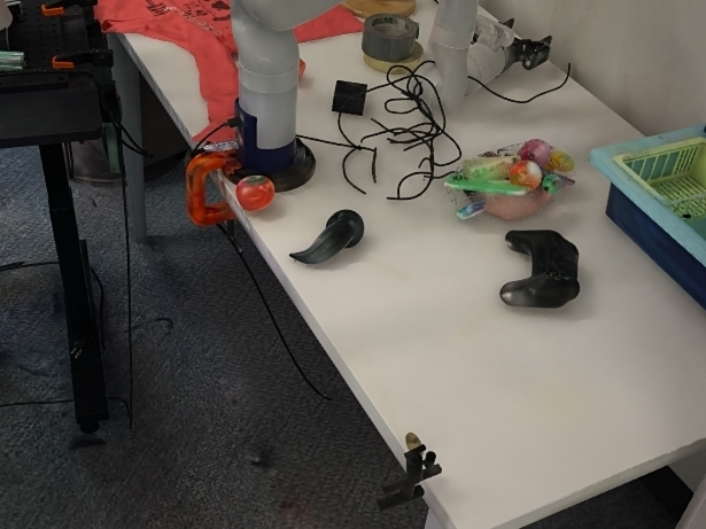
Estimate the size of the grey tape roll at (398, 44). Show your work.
Actual size: about 10.2 cm
Edge pixels: (362, 33), (415, 41)
Size in the image = sqrt((415 - 362)^2 + (41 - 33)^2) = 54 px
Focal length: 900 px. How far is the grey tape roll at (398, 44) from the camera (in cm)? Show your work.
Distance from the camera = focal length * actual size / size in the image = 900 * 10.2 / 54 = 170.0 cm
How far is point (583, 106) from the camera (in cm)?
169.4
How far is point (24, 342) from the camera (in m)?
2.191
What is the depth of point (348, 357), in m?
1.211
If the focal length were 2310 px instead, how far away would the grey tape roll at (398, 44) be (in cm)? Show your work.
Distance from the camera = focal length * actual size / size in the image = 2310 * 10.2 / 54 = 436.3 cm
